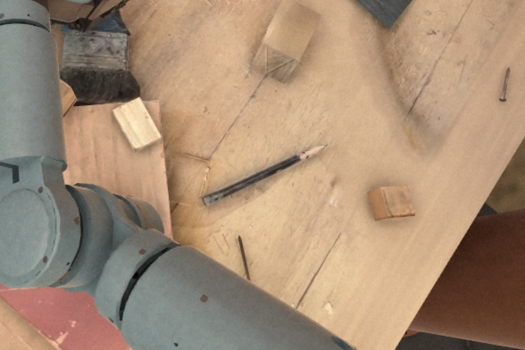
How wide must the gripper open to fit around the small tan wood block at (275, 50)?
3.8cm
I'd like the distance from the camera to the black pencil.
45.8cm
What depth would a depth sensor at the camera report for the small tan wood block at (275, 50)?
46.2cm
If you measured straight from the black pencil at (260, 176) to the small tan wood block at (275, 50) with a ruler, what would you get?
11.2cm
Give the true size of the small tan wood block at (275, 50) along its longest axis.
7.0cm
